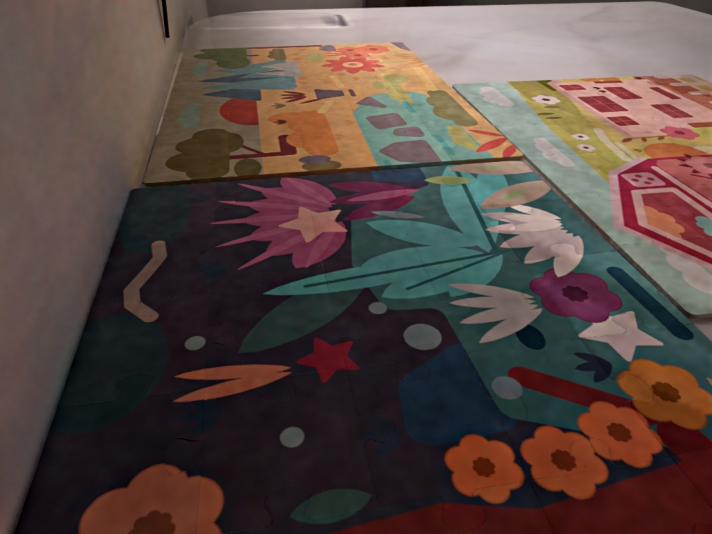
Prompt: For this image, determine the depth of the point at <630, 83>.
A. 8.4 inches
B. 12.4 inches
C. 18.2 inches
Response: C

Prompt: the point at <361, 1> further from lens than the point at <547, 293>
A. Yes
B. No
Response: A

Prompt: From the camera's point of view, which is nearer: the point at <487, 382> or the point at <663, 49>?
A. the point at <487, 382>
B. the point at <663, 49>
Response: A

